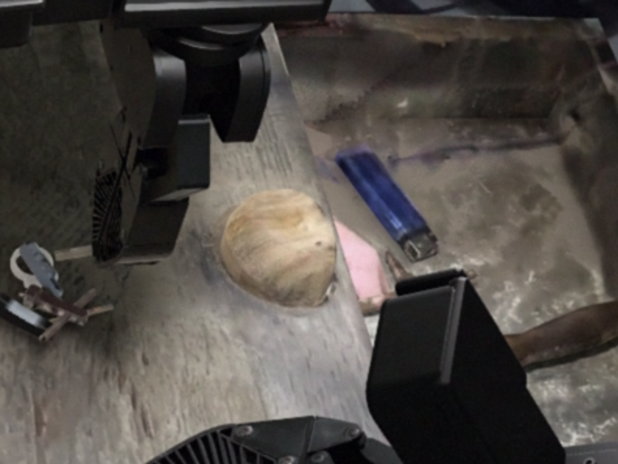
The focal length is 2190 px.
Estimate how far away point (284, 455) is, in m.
0.733
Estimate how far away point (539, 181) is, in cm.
141.3
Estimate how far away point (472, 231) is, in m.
1.368
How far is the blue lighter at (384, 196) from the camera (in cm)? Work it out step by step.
Physical span ≈ 8.9 cm
Edges: (347, 147), (430, 257)
Span in the image = √((430 − 347)² + (257 − 147)²) = 138 px
Depth = focal length × physical span ÷ span in the image = 2190 × 8.9 ÷ 138 = 141.2 cm
